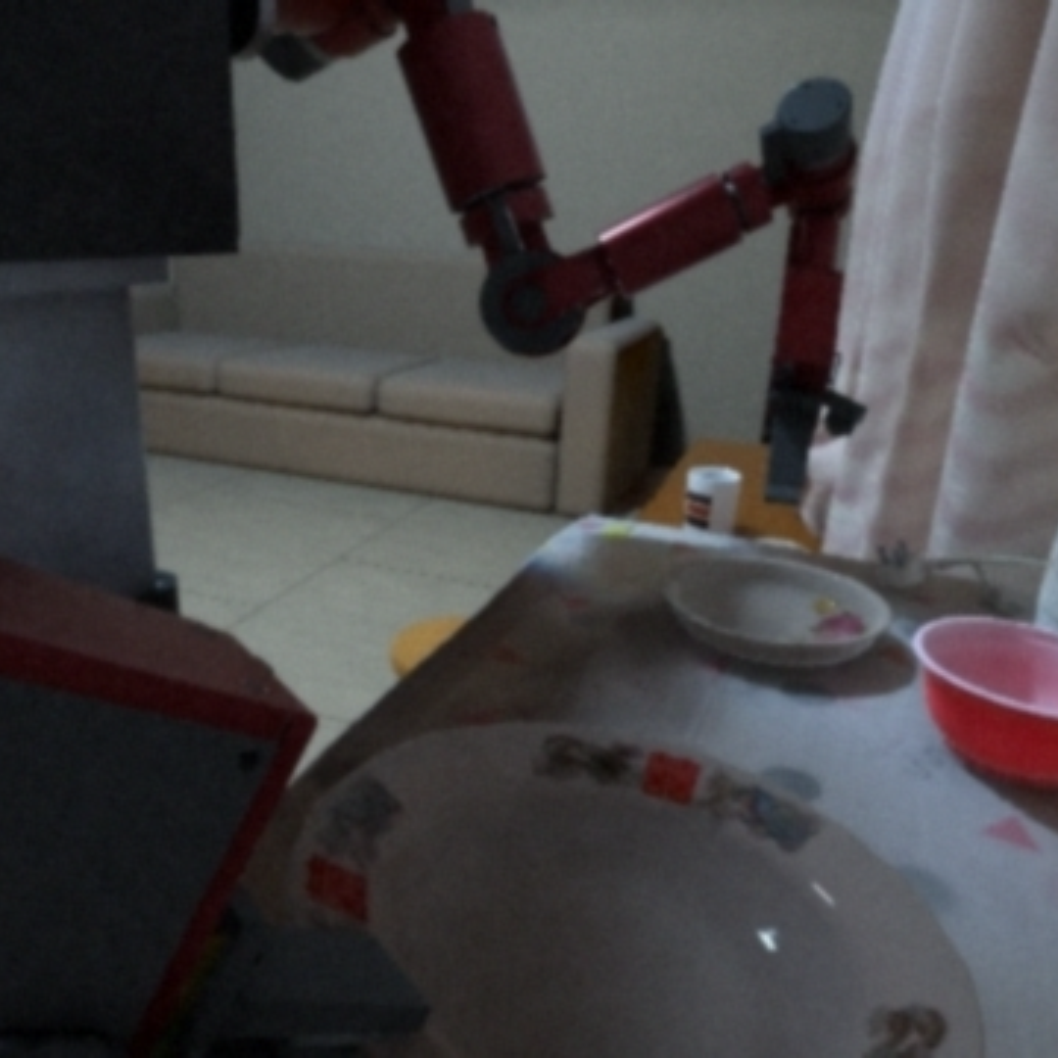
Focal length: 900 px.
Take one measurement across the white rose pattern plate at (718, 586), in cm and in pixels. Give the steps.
True size: about 14.5 cm
Edges: (667, 599), (890, 623)
Size in the image = sqrt((890 - 667)^2 + (623 - 599)^2) = 224 px
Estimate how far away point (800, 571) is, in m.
0.693
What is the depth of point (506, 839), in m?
0.335
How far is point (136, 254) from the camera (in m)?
0.473
